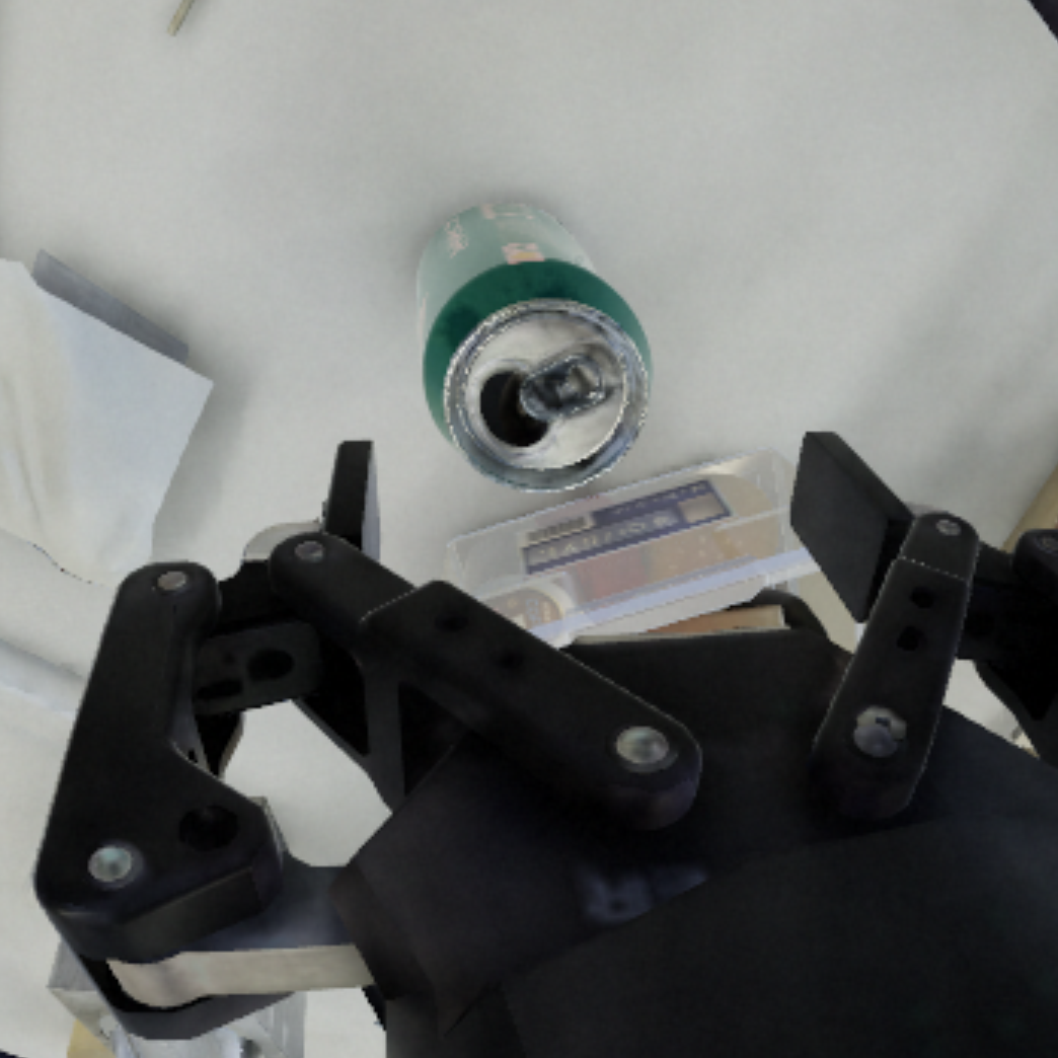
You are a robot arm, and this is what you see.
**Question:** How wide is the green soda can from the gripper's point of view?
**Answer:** Probably around 0.061 meters.

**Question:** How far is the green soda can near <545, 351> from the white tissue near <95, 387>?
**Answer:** About 0.176 meters, straight-line.

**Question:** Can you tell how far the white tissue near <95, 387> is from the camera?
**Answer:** Somewhere near 0.293 meters.

